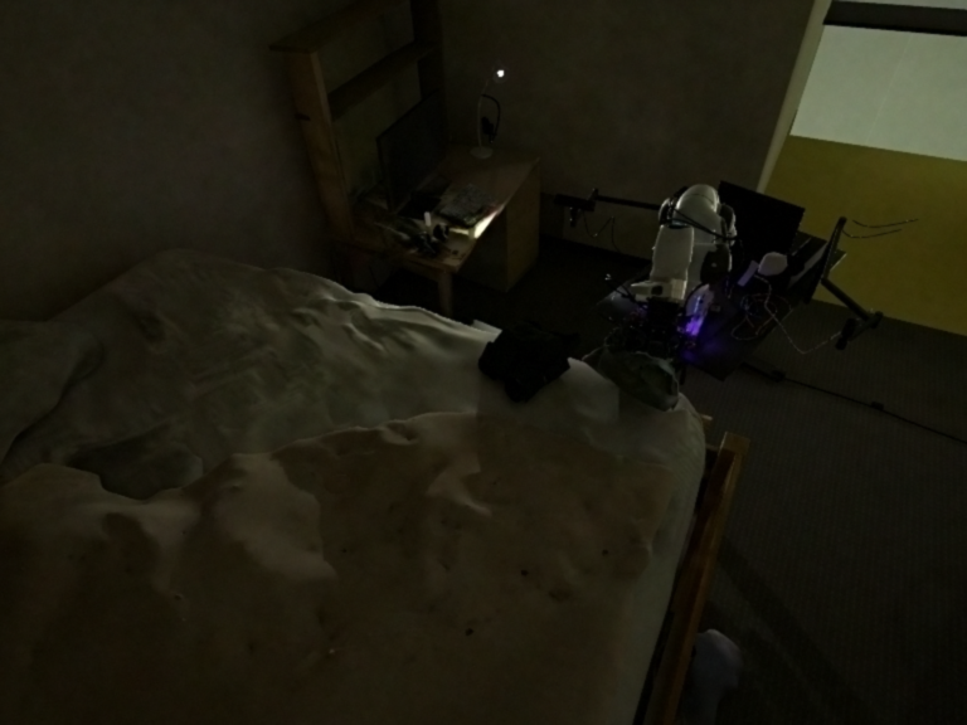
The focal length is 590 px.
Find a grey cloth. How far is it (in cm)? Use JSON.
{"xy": [621, 366], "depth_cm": 131.4}
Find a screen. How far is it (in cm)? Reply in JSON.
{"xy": [419, 155], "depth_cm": 293.1}
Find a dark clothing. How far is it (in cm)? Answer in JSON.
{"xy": [530, 350], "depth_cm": 148.9}
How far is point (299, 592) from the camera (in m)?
1.091
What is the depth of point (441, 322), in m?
1.779
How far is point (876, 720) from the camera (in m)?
1.980
